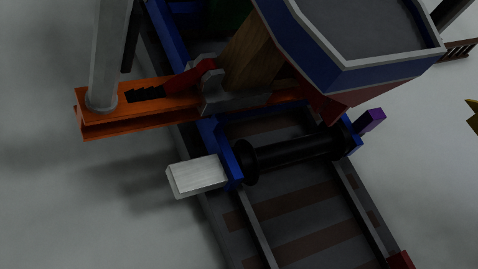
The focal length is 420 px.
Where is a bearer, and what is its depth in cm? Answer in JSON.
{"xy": [116, 101], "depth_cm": 24.0}
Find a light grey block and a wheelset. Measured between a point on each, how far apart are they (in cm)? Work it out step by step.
Light grey block: at (179, 173), depth ≈ 27.0 cm
Wheelset: at (289, 151), depth ≈ 30.6 cm
Difference in the image plane ≈ 7.6 cm
Depth difference = 30.6 - 27.0 = 3.6 cm
Total distance = sqrt(difference in the image plane^2 + depth difference^2) = sqrt(7.6^2 + 3.6^2) = 8.4 cm
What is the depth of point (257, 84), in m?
0.277
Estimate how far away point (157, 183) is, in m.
0.309
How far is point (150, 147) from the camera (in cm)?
32.4
